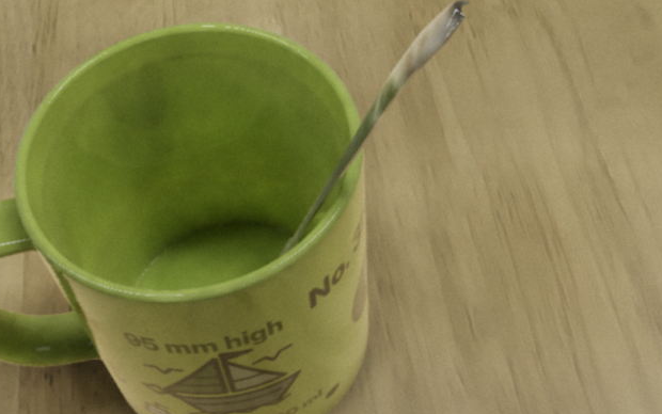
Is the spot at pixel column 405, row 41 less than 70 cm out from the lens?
Yep
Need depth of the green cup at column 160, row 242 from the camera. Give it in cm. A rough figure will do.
I'd say 32 cm.
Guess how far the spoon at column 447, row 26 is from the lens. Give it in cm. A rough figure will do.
Roughly 16 cm from the viewpoint.
